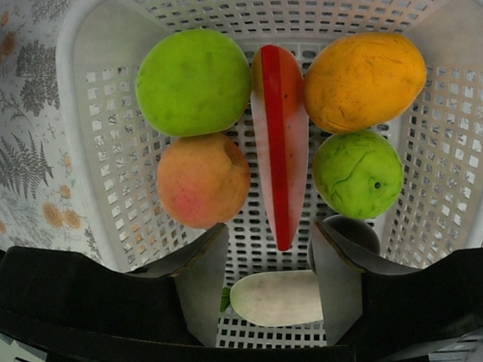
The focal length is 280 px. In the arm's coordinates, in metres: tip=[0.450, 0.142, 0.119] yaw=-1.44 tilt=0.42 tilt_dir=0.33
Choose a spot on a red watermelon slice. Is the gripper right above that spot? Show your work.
Red watermelon slice: pixel (281, 185)
Going straight down, the gripper lands at: (276, 180)
Gap right in the image ≈ 0.004 m
Gap up in the image ≈ -0.003 m
Image right, in the arm's axes = (cos(yaw), sin(yaw)) = (cos(-1.44), sin(-1.44)) = (0.130, -0.991)
Image up, in the arm's axes = (-sin(yaw), cos(yaw)) = (0.991, 0.130)
Move = gap right × image right + gap up × image up = 0.004 × (0.130, -0.991) + (-0.003) × (0.991, 0.130) = (-0.002, -0.004) m
Target = tip + move = (0.450, 0.142) + (-0.002, -0.004) = (0.448, 0.138) m
Length of the move = √((-0.002)² + (-0.004)²) = 0.004 m
Lined up (within 0.02 m)? 0.004 < 0.02, so yes
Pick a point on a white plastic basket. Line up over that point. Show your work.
White plastic basket: pixel (450, 41)
Going straight down, the gripper lands at: (276, 180)
Gap right in the image ≈ 0.111 m
Gap up in the image ≈ 0.103 m
Image right, in the arm's axes = (cos(yaw), sin(yaw)) = (cos(-1.44), sin(-1.44)) = (0.130, -0.991)
Image up, in the arm's axes = (-sin(yaw), cos(yaw)) = (0.991, 0.130)
Move = gap right × image right + gap up × image up = 0.111 × (0.130, -0.991) + 0.103 × (0.991, 0.130) = (0.117, -0.097) m
Target = tip + move = (0.450, 0.142) + (0.117, -0.097) = (0.567, 0.045) m
Length of the move = √(0.117² + (-0.097)²) = 0.152 m
Already lined up (within 0.02 m)? 0.152 ≥ 0.02, so no
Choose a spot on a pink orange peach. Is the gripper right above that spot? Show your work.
Pink orange peach: pixel (197, 188)
Going straight down, the gripper lands at: (276, 180)
Gap right in the image ≈ -0.049 m
Gap up in the image ≈ 0.000 m
Image right, in the arm's axes = (cos(yaw), sin(yaw)) = (cos(-1.44), sin(-1.44)) = (0.130, -0.991)
Image up, in the arm's axes = (-sin(yaw), cos(yaw)) = (0.991, 0.130)
Move = gap right × image right + gap up × image up = -0.049 × (0.130, -0.991) + 0.000 × (0.991, 0.130) = (-0.006, 0.049) m
Target = tip + move = (0.450, 0.142) + (-0.006, 0.049) = (0.444, 0.191) m
Length of the move = √((-0.006)² + 0.049²) = 0.049 m
Lined up (within 0.02 m)? 0.049 ≥ 0.02, so no
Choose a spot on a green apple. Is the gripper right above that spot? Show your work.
Green apple: pixel (170, 82)
Going straight down, the gripper lands at: (276, 180)
Gap right in the image ≈ -0.056 m
Gap up in the image ≈ 0.069 m
Image right, in the arm's axes = (cos(yaw), sin(yaw)) = (cos(-1.44), sin(-1.44)) = (0.130, -0.991)
Image up, in the arm's axes = (-sin(yaw), cos(yaw)) = (0.991, 0.130)
Move = gap right × image right + gap up × image up = -0.056 × (0.130, -0.991) + 0.069 × (0.991, 0.130) = (0.061, 0.064) m
Target = tip + move = (0.450, 0.142) + (0.061, 0.064) = (0.511, 0.206) m
Length of the move = √(0.061² + 0.064²) = 0.088 m
Lined up (within 0.02 m)? 0.088 ≥ 0.02, so no
